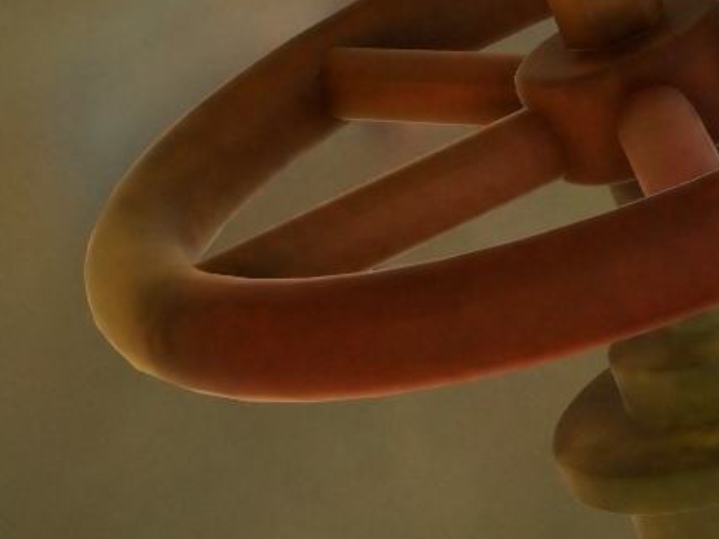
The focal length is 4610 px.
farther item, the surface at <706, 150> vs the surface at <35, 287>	the surface at <35, 287>
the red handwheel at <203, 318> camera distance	48.4 cm
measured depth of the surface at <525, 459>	64.6 cm
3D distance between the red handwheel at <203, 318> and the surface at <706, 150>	5.6 cm
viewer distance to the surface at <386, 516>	63.1 cm
